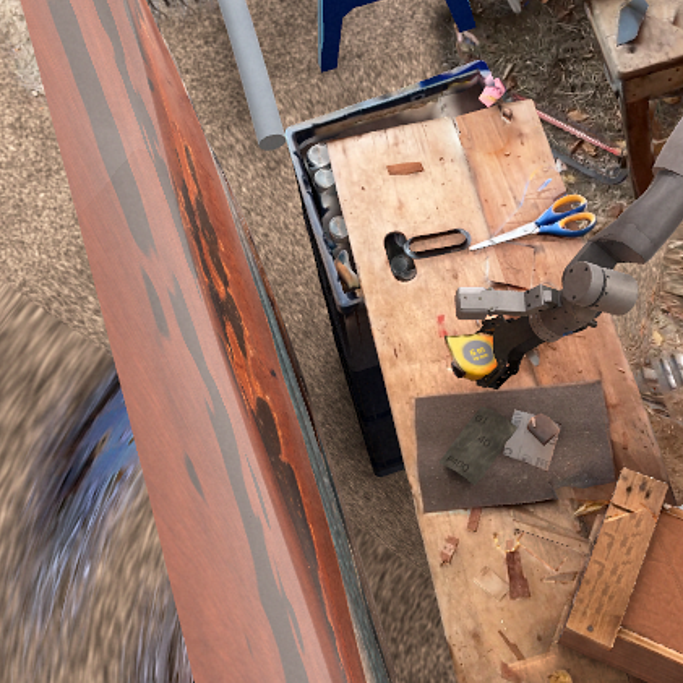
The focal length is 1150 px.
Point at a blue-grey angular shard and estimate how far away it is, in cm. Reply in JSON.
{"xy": [633, 12], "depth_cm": 224.7}
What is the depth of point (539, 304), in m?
1.55
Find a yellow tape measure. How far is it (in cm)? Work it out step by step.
Location: (464, 362)
Endpoints: (468, 334), (473, 381)
Apparent span = sqrt((473 - 468)^2 + (381 - 334)^2) = 47 px
Actual span ≈ 7.1 cm
Depth = focal length * actual span / apparent span = 1150 * 7.1 / 47 = 173.7 cm
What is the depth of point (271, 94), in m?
3.12
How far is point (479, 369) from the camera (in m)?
1.71
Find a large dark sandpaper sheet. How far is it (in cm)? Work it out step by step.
Location: (579, 469)
Endpoints: (417, 455), (606, 436)
Apparent span = sqrt((606 - 417)^2 + (455 - 436)^2) = 190 px
Actual span ≈ 27.9 cm
Depth = focal length * actual span / apparent span = 1150 * 27.9 / 190 = 168.9 cm
